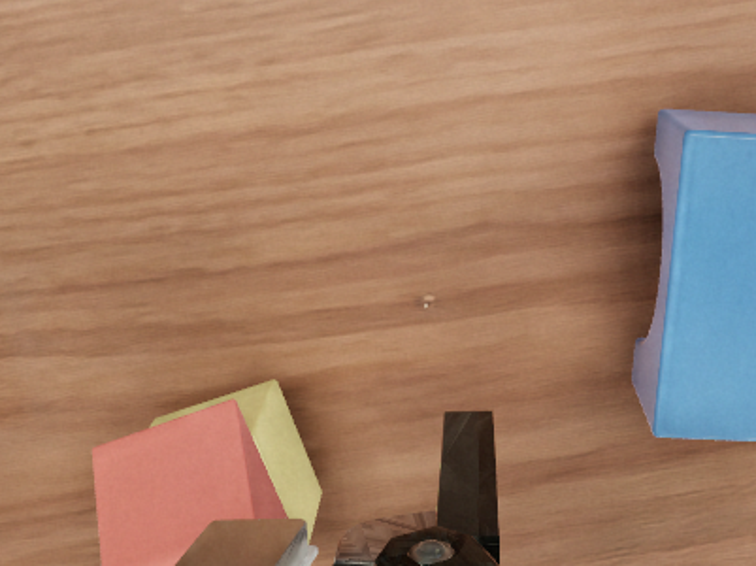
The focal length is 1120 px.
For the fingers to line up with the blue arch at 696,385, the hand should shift 10 millimeters to the right.
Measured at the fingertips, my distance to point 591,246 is 74 millimeters.
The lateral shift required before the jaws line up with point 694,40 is 13 millimeters to the right.
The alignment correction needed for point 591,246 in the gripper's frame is 7 millimeters to the left and 14 millimeters up.
